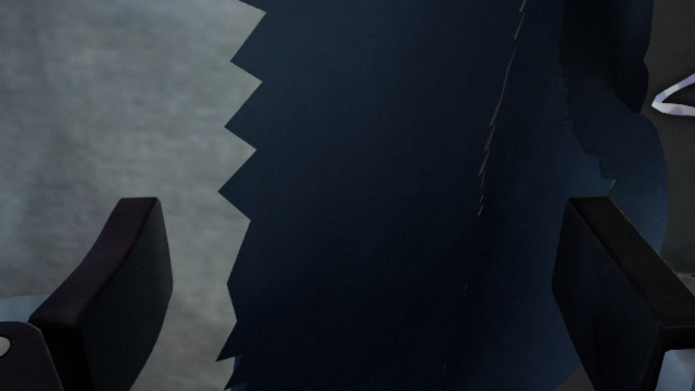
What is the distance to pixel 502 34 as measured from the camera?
0.384 feet

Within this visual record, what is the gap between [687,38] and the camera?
0.47m

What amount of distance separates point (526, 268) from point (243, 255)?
105 mm

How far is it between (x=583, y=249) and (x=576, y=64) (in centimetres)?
11.3

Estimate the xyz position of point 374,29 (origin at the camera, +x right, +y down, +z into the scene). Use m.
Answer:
(0.004, -0.023, 0.084)

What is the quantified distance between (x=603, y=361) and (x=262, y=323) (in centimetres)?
5.3

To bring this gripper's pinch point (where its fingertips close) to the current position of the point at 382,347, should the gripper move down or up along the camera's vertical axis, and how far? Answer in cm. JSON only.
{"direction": "down", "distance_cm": 2.0}

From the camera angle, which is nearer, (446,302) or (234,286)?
(234,286)

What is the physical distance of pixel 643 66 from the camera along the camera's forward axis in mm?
270

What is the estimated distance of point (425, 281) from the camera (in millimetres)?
112

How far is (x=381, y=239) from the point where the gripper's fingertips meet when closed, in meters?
0.03

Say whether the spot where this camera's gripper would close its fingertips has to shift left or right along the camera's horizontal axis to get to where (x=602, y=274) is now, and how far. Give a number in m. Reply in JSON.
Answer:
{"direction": "right", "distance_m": 0.037}

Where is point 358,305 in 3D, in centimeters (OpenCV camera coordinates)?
(0.2, 1.7, 9.6)

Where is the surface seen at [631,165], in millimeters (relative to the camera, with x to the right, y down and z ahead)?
(99, -10, 212)

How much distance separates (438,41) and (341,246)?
3.6 cm

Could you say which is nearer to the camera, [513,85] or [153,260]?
[153,260]

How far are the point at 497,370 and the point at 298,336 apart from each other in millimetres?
83

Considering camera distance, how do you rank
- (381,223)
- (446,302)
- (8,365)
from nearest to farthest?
1. (8,365)
2. (381,223)
3. (446,302)

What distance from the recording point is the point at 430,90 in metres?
0.10

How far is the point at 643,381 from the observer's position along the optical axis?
8.2 centimetres

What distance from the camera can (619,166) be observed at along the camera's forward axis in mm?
206

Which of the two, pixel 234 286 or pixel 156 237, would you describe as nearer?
pixel 234 286

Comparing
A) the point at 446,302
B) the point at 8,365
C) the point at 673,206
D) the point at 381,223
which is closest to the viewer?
the point at 8,365

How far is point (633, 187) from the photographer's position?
0.684 ft

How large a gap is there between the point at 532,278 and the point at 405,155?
0.09 meters

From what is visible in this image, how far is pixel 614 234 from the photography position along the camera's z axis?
9.7 centimetres

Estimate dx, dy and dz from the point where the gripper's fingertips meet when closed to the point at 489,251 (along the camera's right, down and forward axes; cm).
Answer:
(3.1, 0.8, 2.4)
